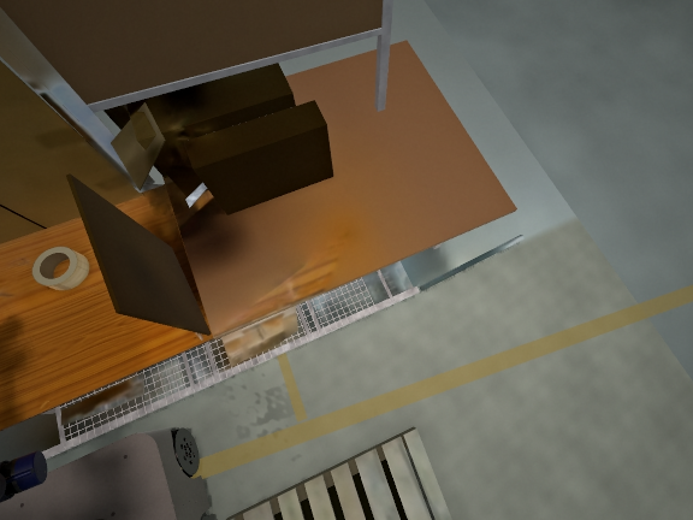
[INFO] farther from viewpoint the point at (272, 135) vs the point at (331, 498): the point at (331, 498)
[INFO] the white tape roll near (45, 271) depth estimate: 1.11 meters
[INFO] the point at (154, 431) camera range: 1.46 meters
